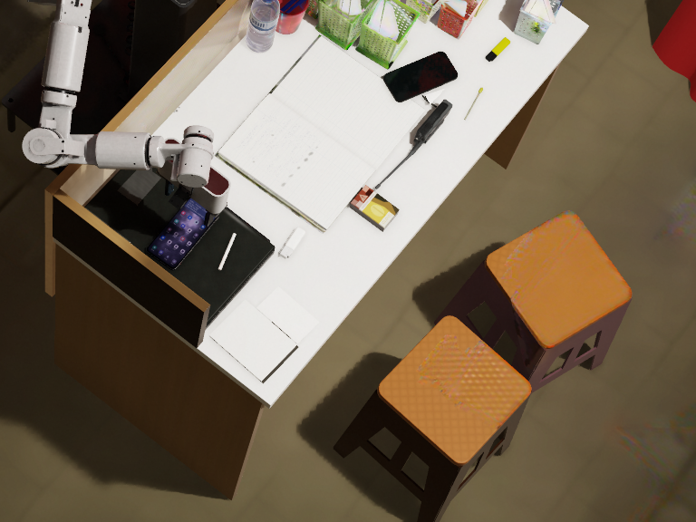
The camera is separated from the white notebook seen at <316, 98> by 14.3 ft.
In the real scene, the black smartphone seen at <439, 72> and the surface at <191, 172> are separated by 3.0 ft, point to point.
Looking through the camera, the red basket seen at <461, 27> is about 14.5 ft away.
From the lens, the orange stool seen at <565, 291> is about 15.1 ft away.
